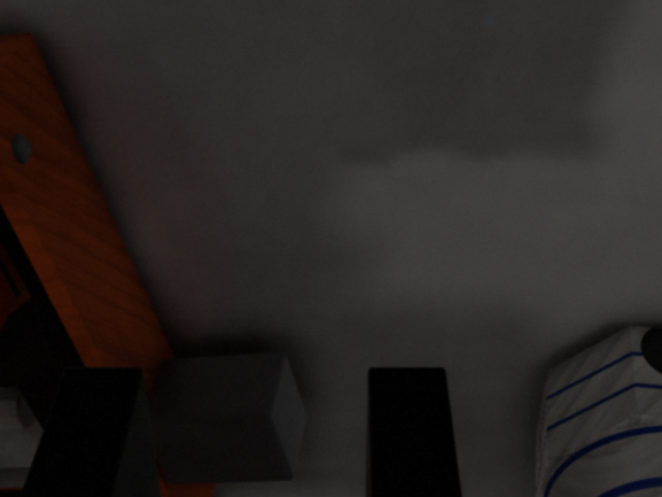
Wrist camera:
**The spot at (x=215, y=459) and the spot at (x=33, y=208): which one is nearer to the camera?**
The spot at (x=33, y=208).

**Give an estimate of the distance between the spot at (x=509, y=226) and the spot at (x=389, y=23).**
0.035m.

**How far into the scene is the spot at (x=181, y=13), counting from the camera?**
0.138m.

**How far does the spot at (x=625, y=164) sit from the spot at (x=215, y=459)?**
0.076m.

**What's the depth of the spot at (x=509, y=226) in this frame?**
0.151m.

